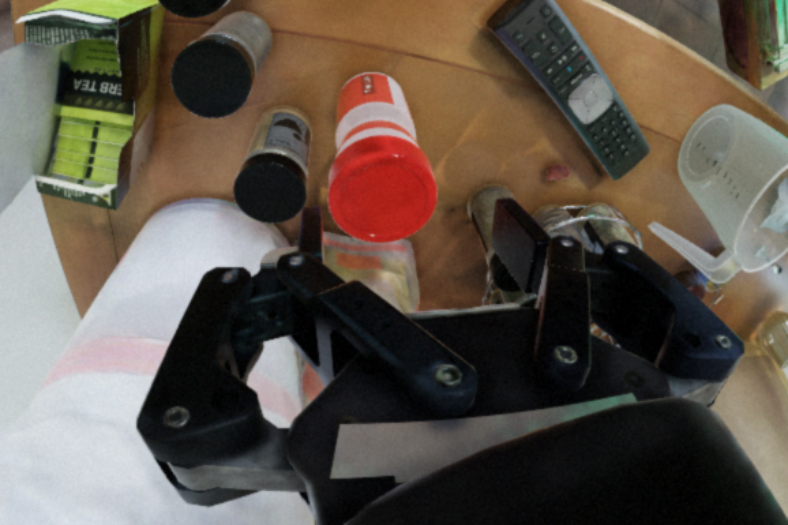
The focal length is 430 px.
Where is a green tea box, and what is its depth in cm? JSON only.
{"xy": [23, 119], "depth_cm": 21.2}
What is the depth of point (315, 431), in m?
0.069
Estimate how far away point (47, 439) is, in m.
0.151
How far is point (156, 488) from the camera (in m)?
0.146
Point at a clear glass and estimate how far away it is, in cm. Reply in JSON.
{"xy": [773, 332], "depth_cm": 51.2}
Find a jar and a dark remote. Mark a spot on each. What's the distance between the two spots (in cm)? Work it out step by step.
Jar: at (286, 123), depth ≈ 28.5 cm
Dark remote: at (569, 78), depth ≈ 26.8 cm
Gap in the image plane ≈ 20.6 cm
Depth gap = 28.5 − 26.8 = 1.7 cm
Straight-line distance = √(gap in the image plane² + depth gap²) = √(20.6² + 1.7²) = 20.7 cm
